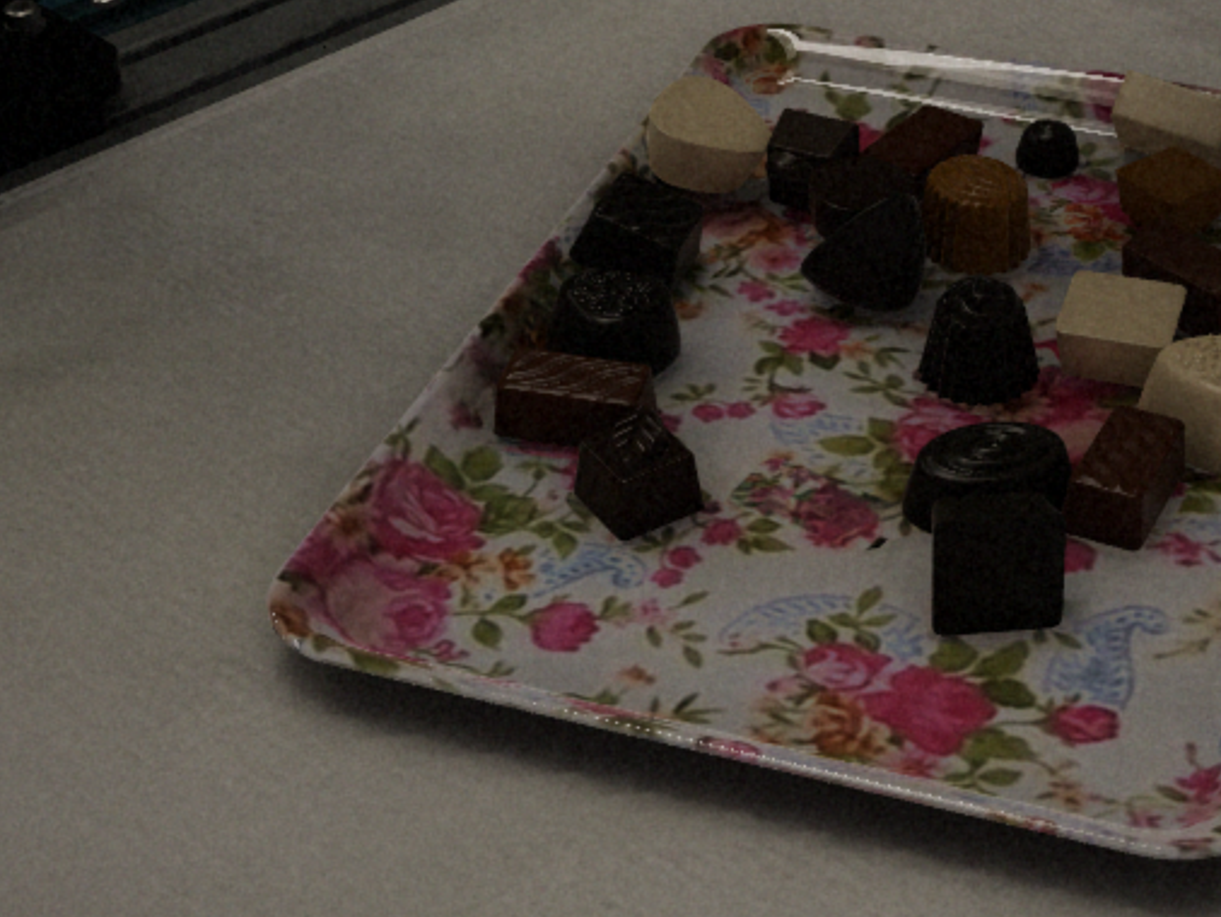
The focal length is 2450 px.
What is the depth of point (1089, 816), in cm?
46.7
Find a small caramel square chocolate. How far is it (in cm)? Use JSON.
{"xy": [1149, 194], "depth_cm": 62.5}
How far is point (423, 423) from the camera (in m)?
0.554
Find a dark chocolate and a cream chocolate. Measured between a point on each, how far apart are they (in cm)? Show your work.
Dark chocolate: at (1009, 577), depth ≈ 50.5 cm
Cream chocolate: at (1181, 384), depth ≈ 55.2 cm
Gap across the image ≈ 6.0 cm
Depth gap = 55.2 - 50.5 = 4.7 cm
Distance = √(gap across the image² + depth gap²) = √(6.0² + 4.7²) = 7.6 cm
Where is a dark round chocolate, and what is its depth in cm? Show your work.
Pixel: (973, 326)
Edge pixels: (969, 405), (1003, 282)
Size in the image = √((1003 - 969)² + (405 - 282)²) = 128 px
Physical size ≈ 3.0 cm
Depth = focal length × physical size / size in the image = 2450 × 3.0 / 128 = 57.4 cm
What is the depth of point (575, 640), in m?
0.509
